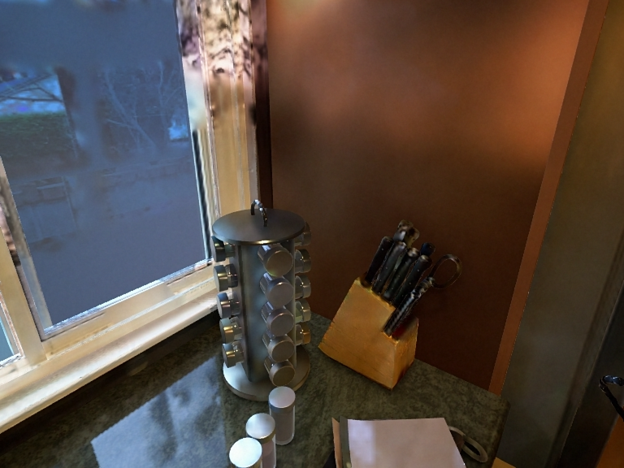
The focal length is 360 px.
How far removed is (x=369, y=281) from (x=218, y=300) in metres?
0.277

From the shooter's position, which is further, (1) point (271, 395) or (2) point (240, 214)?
(2) point (240, 214)

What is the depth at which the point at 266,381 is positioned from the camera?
0.710 m

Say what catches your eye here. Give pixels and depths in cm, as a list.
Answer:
- wooden knife block (370, 327): 69.2 cm
- spice jar (234, 354): 69.7 cm

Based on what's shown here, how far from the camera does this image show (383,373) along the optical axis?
709 millimetres

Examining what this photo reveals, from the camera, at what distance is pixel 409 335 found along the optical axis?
0.718 meters

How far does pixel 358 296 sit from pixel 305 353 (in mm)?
203

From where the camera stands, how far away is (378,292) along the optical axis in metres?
0.664

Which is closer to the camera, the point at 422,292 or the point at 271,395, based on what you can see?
the point at 271,395

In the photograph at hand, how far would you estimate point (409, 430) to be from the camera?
59.6 centimetres

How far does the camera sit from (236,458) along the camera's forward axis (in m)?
0.492

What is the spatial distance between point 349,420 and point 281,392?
126mm

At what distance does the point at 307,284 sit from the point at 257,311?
0.384 feet

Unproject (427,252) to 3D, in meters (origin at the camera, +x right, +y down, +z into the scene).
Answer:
(0.204, 0.032, 0.641)

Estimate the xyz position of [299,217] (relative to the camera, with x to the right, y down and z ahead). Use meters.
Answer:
(-0.023, -0.031, 0.669)

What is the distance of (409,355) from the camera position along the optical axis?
0.747 m

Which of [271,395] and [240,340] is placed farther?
[240,340]

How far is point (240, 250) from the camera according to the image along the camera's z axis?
0.596 meters
